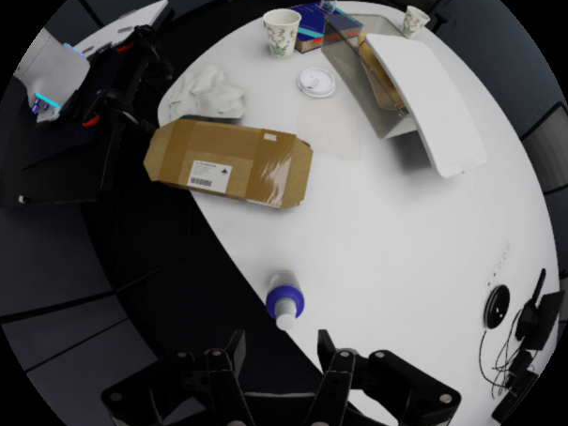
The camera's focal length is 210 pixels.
The depth of the paper cup located at 417,21 is 37.5 cm.
Comparing the white cup lid located at 316,87 with the white container lid located at 462,140, the nearer to the camera is the white container lid.
The brown cardboard box located at 232,172 is at a depth of 34.4 cm.
In camera coordinates, the crumpled white cloth located at 197,94 has a depth of 40.0 cm.
